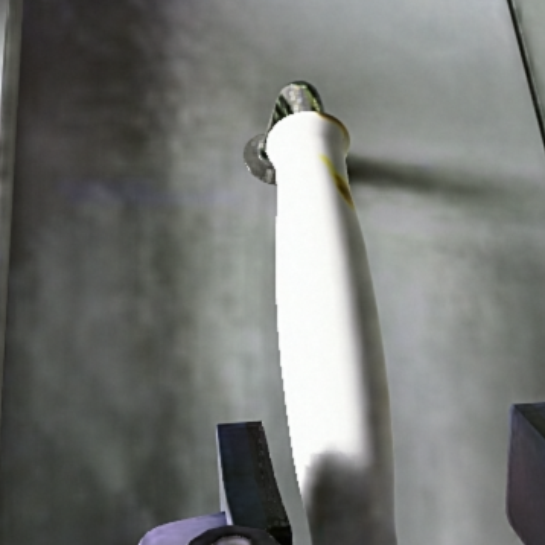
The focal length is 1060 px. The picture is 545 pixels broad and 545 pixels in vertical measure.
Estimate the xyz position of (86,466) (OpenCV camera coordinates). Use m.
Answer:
(-0.035, 0.036, 0.195)

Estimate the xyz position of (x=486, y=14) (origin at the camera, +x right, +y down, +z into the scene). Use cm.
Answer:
(5.7, -6.8, 28.9)

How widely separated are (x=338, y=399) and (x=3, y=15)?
0.367 feet

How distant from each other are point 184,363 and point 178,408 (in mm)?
10

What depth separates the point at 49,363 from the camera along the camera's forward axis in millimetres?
205

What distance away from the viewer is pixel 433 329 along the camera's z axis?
0.229m

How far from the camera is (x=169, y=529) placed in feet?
0.456

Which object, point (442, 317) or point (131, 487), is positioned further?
point (442, 317)

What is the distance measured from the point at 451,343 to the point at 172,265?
0.062 m

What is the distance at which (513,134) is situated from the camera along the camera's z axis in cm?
26.6

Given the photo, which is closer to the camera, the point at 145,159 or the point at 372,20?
the point at 145,159

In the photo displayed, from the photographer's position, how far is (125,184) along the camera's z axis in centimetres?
23.3

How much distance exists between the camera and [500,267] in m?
0.243

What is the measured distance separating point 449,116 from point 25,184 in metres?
0.106

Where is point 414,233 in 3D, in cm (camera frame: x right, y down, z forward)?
(3.2, -0.9, 24.3)

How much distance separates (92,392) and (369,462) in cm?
6.2

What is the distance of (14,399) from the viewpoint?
199 mm

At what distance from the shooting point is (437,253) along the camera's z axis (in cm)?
24.1

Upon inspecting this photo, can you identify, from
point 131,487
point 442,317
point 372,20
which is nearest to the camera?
point 131,487

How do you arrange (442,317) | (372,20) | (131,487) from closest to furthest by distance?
(131,487) < (442,317) < (372,20)

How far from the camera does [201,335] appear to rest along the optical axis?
0.709ft

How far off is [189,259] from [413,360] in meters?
0.052
